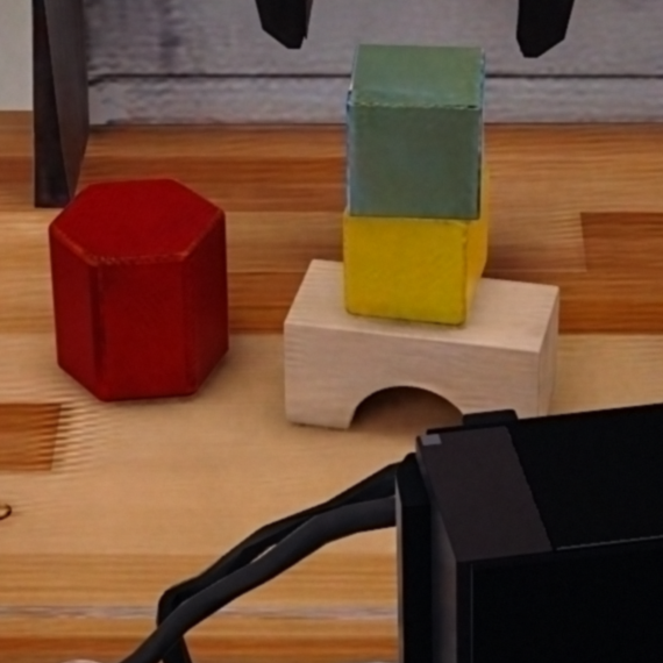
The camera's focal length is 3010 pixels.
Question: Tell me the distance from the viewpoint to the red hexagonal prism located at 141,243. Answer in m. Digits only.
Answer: 0.708

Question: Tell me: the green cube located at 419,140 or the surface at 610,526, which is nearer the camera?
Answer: surface at 610,526

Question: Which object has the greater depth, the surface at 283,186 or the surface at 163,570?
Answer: surface at 283,186

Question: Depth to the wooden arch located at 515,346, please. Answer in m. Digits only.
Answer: 0.692

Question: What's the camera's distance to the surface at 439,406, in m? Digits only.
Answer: 0.723

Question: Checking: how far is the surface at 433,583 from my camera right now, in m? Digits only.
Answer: 0.395

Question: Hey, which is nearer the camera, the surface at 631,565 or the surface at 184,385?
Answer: surface at 631,565

